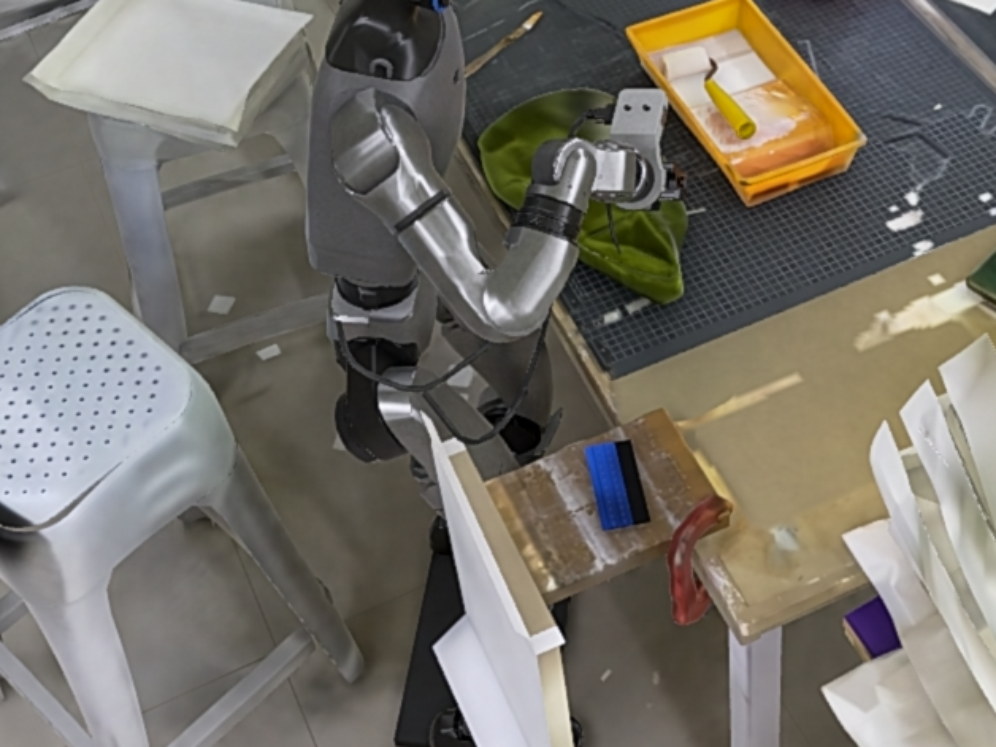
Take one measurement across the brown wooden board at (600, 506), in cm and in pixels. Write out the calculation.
Physical span ≈ 19.2 cm
Endpoints: (515, 544), (699, 463)
Span in the image = sqrt((699 - 515)^2 + (544 - 463)^2) = 201 px
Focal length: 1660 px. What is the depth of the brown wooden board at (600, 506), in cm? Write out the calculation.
Distance from the camera = focal length * physical span / span in the image = 1660 * 19.2 / 201 = 158.6 cm
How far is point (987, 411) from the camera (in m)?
1.347
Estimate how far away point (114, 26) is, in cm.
245.4
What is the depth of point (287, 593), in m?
2.155
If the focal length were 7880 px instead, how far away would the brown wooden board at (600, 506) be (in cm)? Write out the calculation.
Distance from the camera = focal length * physical span / span in the image = 7880 * 19.2 / 201 = 752.7 cm
